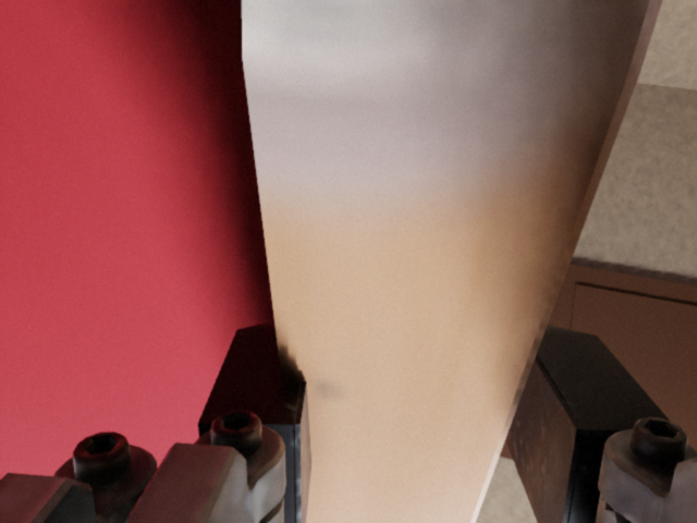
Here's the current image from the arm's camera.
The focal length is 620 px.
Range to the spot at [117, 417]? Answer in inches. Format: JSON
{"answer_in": 7.5}
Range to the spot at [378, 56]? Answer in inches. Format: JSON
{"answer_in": 2.0}
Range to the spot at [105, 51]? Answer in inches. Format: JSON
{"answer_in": 4.3}
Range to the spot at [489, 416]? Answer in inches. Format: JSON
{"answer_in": 3.3}
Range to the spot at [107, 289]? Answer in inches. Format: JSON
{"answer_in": 5.9}
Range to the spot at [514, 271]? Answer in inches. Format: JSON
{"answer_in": 2.6}
